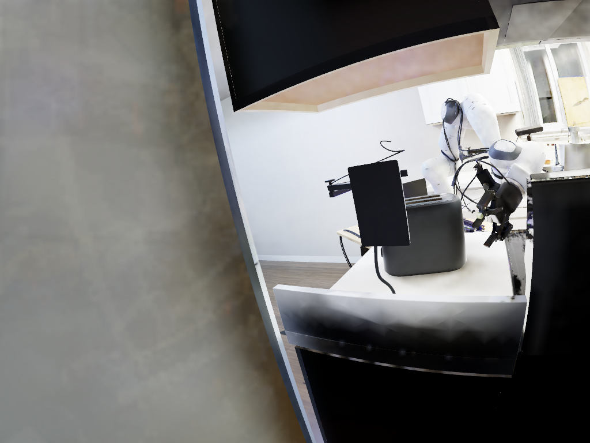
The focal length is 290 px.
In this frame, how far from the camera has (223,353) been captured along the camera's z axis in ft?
1.78

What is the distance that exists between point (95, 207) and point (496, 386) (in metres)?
0.72

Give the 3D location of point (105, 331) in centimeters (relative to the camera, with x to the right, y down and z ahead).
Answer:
(-30.0, 17.4, 35.9)

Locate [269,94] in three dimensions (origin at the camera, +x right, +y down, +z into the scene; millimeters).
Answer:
(-42, -214, 450)

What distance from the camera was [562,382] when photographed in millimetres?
286

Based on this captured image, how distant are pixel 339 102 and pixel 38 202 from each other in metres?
0.68

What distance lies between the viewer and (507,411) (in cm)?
36.0

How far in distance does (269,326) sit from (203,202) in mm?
326

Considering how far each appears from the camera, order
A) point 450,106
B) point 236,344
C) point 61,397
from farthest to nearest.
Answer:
point 450,106, point 236,344, point 61,397

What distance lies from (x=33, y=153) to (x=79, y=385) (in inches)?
14.04

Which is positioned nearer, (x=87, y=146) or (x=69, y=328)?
(x=69, y=328)

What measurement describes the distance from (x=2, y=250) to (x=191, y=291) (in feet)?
1.13

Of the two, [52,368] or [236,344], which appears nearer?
[52,368]

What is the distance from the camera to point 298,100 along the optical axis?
0.61 metres

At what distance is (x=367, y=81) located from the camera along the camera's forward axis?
0.54 metres

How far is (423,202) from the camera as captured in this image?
0.72m

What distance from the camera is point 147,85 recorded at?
43.7 centimetres

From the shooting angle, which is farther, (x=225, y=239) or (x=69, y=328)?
(x=225, y=239)

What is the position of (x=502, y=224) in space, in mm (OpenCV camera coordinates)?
(542, 7, 611)

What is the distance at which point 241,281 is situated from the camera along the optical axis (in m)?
0.60

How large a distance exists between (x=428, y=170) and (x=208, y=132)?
103.0 centimetres

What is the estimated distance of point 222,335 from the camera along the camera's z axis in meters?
0.55

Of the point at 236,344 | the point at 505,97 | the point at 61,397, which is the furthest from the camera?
the point at 505,97
